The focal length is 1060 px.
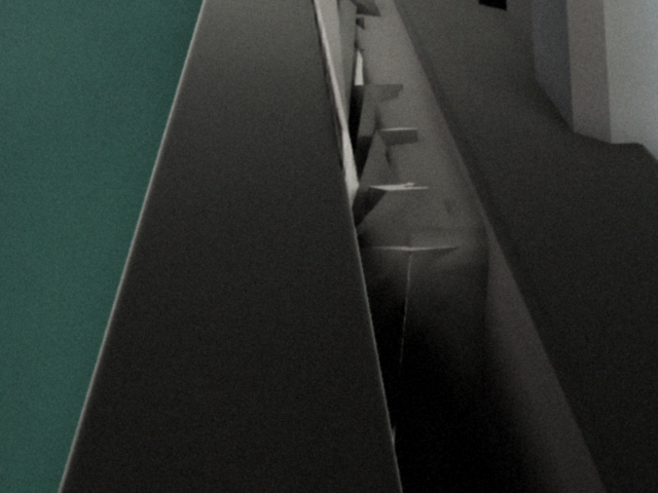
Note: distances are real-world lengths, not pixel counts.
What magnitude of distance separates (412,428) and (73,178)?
2.80 inches

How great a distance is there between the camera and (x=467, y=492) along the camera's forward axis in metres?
0.044

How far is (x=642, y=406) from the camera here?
0.092ft

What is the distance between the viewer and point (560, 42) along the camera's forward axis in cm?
4.7

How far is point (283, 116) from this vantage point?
0.154 feet

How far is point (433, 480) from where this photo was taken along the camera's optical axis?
0.043 metres

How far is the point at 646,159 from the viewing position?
0.139 ft

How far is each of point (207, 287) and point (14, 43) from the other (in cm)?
8.1

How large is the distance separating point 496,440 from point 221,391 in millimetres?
14

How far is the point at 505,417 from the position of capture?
3.7 centimetres

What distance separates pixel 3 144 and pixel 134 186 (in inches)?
0.55

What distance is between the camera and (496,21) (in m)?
0.060

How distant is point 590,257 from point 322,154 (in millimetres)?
13

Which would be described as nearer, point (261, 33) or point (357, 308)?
point (357, 308)

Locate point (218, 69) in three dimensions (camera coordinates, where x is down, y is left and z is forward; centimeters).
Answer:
(-0.9, 0.6, 5.3)

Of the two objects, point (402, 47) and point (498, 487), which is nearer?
point (498, 487)

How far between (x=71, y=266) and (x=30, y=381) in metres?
0.012

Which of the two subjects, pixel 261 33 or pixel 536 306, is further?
pixel 261 33

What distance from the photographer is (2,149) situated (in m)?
0.105

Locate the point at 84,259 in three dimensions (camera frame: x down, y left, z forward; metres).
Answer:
(0.001, 0.024, 0.105)

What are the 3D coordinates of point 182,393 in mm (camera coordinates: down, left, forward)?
(4, 4, 29)
